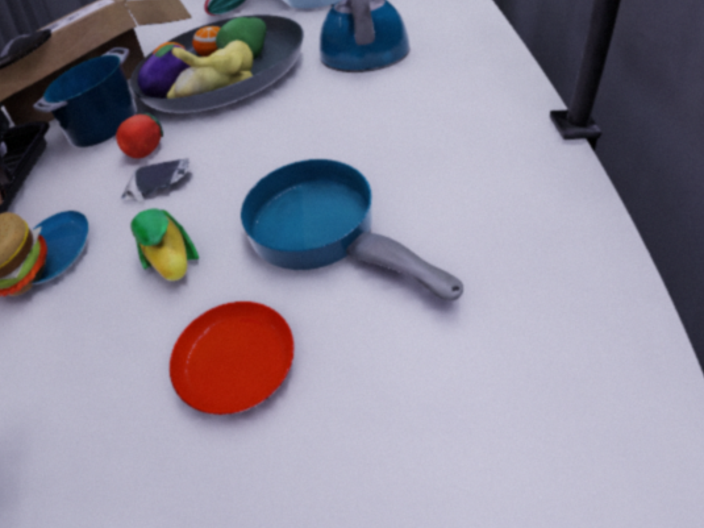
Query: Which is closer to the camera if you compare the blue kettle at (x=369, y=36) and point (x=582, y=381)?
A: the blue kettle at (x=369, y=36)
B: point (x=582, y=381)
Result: B
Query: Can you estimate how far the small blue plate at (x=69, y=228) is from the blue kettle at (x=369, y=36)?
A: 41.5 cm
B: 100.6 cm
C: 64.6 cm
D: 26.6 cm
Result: A
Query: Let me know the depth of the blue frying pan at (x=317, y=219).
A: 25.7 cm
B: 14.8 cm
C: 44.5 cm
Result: C
